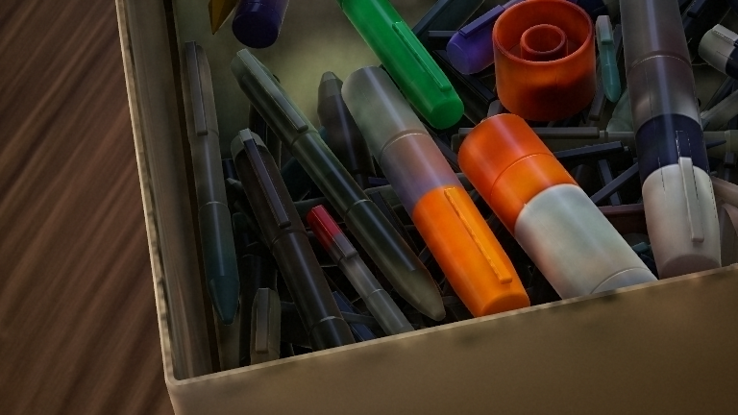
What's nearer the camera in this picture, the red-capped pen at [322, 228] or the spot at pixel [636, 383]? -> the spot at pixel [636, 383]
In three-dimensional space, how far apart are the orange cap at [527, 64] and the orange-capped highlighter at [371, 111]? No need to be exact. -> about 4 centimetres
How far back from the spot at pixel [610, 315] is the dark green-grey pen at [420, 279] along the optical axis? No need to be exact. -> about 8 centimetres
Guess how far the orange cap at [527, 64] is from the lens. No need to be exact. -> about 53 centimetres
